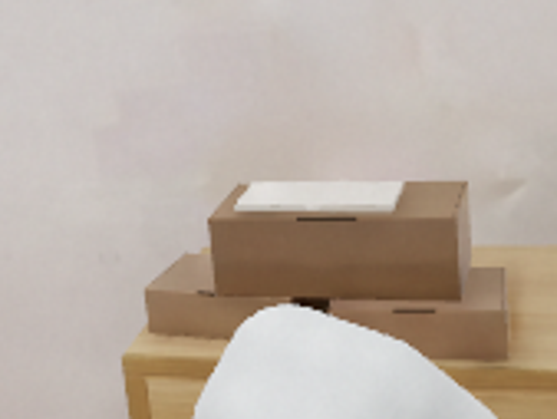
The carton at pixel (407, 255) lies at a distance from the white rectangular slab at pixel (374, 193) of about 0.09 m.
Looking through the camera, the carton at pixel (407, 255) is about 1.37 m away.
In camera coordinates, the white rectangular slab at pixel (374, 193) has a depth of 1.43 m.
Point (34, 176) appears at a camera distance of 2.11 m.
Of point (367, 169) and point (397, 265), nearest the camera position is point (397, 265).
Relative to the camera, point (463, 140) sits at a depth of 1.95 m.
